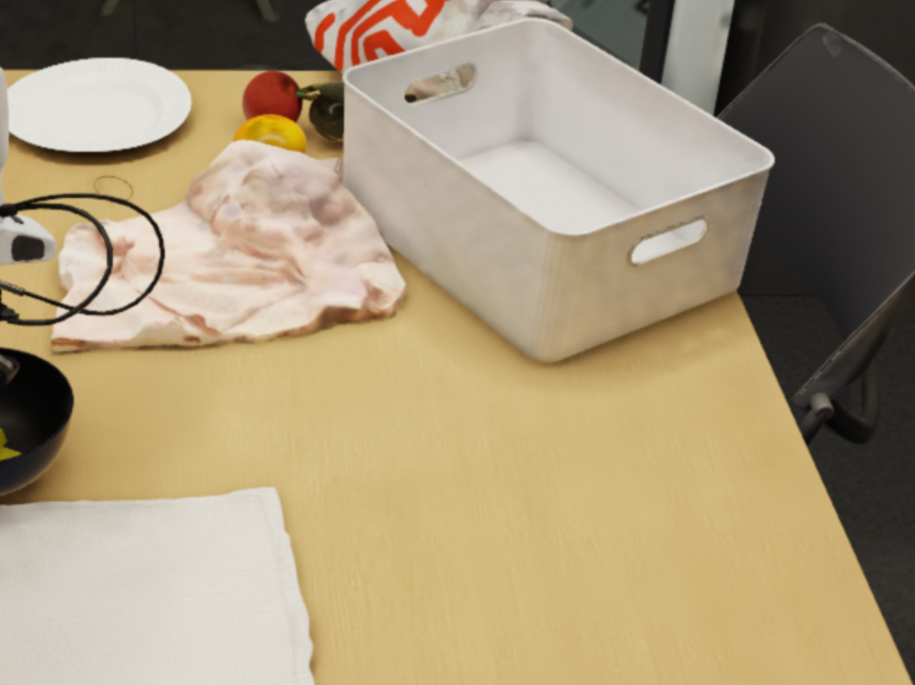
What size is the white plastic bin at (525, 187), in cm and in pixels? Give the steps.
Real size ≈ 46.3 cm
Opposite edges: (345, 71), (719, 296)
Apparent size = √((719 - 345)² + (296 - 71)²) = 436 px
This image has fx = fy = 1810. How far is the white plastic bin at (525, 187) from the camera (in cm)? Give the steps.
Depth = focal length × real size / apparent size = 1810 × 46.3 / 436 = 192.2 cm
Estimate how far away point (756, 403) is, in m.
1.74
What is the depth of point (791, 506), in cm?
161.8
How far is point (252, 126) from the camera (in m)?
2.06
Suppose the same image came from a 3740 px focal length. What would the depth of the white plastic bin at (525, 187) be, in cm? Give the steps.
Depth = focal length × real size / apparent size = 3740 × 46.3 / 436 = 397.2 cm
